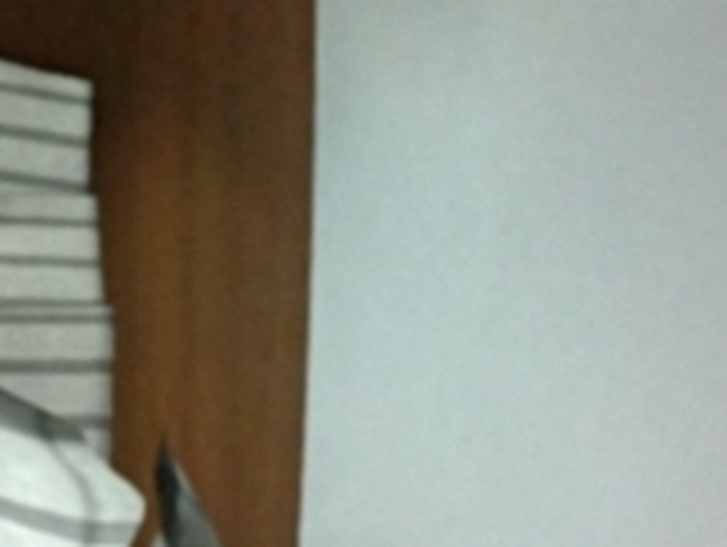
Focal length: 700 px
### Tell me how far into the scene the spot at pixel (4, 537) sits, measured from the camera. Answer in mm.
It's 106 millimeters away.

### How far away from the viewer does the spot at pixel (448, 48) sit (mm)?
The depth is 417 millimeters.

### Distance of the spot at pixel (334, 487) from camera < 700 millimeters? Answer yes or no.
Yes

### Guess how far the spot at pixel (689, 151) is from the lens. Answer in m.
Around 0.33 meters.

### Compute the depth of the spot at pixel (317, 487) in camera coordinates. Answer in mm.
It's about 521 millimeters away.

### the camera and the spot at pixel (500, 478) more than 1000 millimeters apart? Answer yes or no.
No

